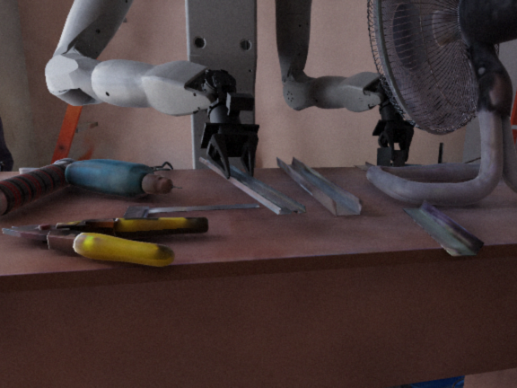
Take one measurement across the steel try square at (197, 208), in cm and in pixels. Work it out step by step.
Actual size ≈ 20.3 cm
Endpoints: (125, 212), (259, 206)
Size in the image = √((259 − 125)² + (212 − 206)²) = 134 px
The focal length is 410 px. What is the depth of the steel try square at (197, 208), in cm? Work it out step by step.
Distance = focal length × actual size / size in the image = 410 × 20.3 / 134 = 62.1 cm
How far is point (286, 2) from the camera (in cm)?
123.8
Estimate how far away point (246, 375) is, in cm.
66.0
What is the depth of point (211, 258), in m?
0.468
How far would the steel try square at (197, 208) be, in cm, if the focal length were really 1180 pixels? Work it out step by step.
Distance = focal length × actual size / size in the image = 1180 × 20.3 / 134 = 178.8 cm
